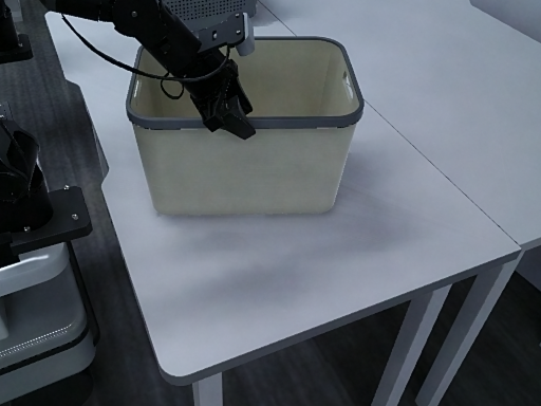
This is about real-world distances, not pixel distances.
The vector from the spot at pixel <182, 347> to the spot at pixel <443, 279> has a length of 40.3 cm.
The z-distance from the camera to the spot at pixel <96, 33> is 133.9 cm.
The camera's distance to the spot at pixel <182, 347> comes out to 71.1 cm.
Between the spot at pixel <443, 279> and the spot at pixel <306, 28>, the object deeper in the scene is the spot at pixel <306, 28>.
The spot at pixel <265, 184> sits 83.7 cm from the camera.
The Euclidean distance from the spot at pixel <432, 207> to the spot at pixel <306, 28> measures 70.2 cm.
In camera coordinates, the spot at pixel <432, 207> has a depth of 92.8 cm.
